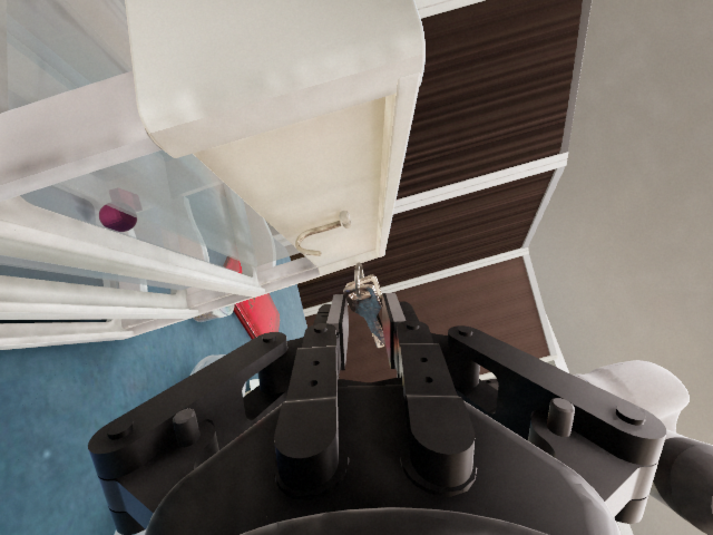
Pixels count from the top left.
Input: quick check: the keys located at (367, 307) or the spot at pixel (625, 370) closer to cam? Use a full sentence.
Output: Between the keys located at (367, 307) and the spot at pixel (625, 370), the one that comes first in depth is the keys located at (367, 307).
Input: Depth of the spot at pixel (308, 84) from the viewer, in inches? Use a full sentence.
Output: The z-distance from the camera to the spot at pixel (308, 84) is 2.4 in.
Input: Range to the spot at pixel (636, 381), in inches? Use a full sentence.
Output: The spot at pixel (636, 381) lies at roughly 17.6 in from the camera.
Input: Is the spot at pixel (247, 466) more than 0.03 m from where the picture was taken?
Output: Yes.
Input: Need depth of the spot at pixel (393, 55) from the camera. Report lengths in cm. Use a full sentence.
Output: The z-distance from the camera to the spot at pixel (393, 55) is 6.1 cm.
